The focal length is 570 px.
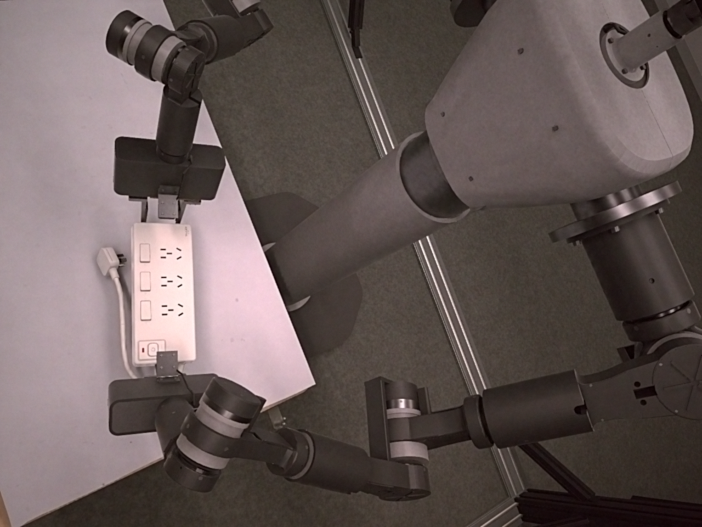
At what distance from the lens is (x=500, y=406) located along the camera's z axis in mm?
758

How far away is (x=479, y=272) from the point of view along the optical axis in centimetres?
216.1

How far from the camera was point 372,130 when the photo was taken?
2.067 meters

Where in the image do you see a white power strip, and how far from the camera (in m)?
[163, 324], 0.853 m

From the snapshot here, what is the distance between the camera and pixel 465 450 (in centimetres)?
192.7

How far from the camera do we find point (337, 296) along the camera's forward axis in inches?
70.63

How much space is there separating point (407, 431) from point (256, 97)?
1396 mm

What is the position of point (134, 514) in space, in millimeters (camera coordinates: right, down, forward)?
(-537, 623, 1419)

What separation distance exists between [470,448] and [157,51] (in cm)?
167.1

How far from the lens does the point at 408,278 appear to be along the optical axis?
78.65 inches

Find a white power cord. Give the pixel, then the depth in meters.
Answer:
[106,260], 0.893 meters

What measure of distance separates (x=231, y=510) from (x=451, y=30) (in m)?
2.027

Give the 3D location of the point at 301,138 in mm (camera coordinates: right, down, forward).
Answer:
(-168, -422, 1936)

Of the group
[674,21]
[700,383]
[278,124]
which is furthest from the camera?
[278,124]

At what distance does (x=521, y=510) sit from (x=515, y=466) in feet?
0.458

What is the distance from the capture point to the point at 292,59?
2.003 metres

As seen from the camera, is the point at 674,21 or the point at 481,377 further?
the point at 481,377

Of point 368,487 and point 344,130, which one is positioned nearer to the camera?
point 368,487

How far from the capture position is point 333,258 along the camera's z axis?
4.214 ft
